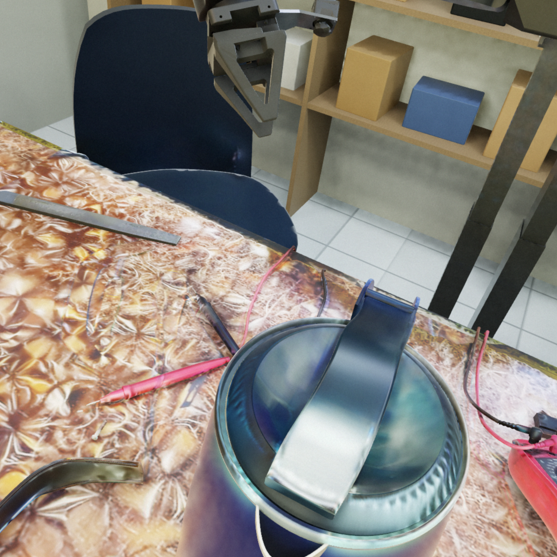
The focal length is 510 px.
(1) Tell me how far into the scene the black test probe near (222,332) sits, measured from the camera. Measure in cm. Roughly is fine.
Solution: 55
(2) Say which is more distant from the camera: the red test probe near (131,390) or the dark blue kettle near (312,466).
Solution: red test probe
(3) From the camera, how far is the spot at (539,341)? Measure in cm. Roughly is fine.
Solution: 210
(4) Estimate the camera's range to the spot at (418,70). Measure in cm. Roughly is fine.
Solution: 215
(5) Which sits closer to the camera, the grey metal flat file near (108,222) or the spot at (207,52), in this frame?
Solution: grey metal flat file near (108,222)
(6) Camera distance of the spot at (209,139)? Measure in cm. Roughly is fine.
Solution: 167
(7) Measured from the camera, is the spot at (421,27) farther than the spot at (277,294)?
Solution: Yes
